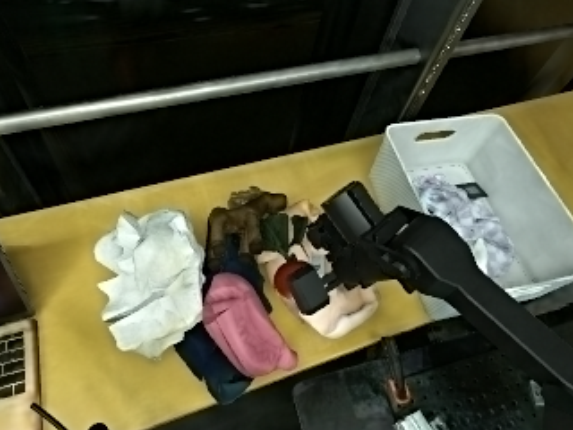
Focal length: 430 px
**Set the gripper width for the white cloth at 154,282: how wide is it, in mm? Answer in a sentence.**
That'd be about 184 millimetres.

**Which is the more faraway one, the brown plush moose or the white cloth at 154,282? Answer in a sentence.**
I'd go with the brown plush moose.

